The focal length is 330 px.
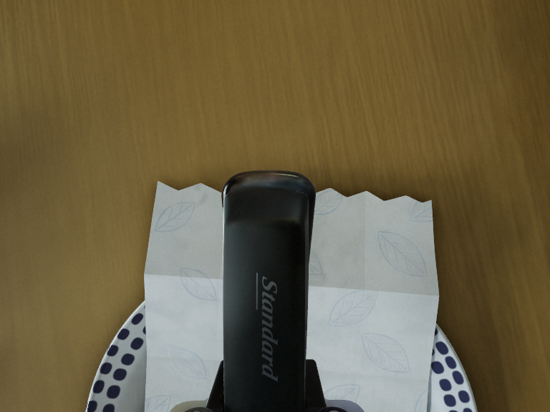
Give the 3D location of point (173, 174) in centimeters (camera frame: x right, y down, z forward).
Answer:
(-7.6, -2.3, 24.8)

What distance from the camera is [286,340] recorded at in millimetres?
108

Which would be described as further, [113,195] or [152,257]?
[113,195]

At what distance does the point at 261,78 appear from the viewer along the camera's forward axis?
0.821 ft

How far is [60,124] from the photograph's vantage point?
0.253m

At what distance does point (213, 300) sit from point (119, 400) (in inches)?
3.76

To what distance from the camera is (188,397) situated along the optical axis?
0.231 meters

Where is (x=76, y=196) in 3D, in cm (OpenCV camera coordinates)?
(-14.8, -0.7, 24.9)

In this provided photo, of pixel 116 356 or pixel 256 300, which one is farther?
pixel 116 356

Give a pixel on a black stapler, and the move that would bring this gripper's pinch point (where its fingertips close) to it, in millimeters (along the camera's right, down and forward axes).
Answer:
[270, 202], offset (1, -79, -24)

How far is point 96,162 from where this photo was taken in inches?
9.84

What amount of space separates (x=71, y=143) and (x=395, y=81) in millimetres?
248

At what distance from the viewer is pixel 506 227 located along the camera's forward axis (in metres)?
0.239

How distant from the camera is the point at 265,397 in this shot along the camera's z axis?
4.24 inches

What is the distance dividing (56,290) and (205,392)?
13.2cm

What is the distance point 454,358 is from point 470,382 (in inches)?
1.38

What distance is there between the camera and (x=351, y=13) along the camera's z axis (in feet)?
0.824

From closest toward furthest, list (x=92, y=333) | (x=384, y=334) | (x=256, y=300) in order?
1. (x=256, y=300)
2. (x=384, y=334)
3. (x=92, y=333)
